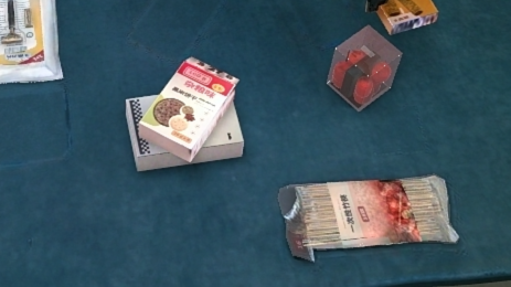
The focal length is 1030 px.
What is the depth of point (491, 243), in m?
1.681
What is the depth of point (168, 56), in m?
1.891
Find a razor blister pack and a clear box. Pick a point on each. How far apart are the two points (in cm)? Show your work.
Razor blister pack: at (9, 33), depth: about 188.8 cm
Clear box: at (363, 76), depth: about 175.2 cm
Difference across the image: about 62.7 cm
Depth difference = 188.8 - 175.2 = 13.6 cm
Distance = sqrt(difference across the image^2 + depth difference^2) = sqrt(62.7^2 + 13.6^2) = 64.2 cm
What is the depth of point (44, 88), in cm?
184.5
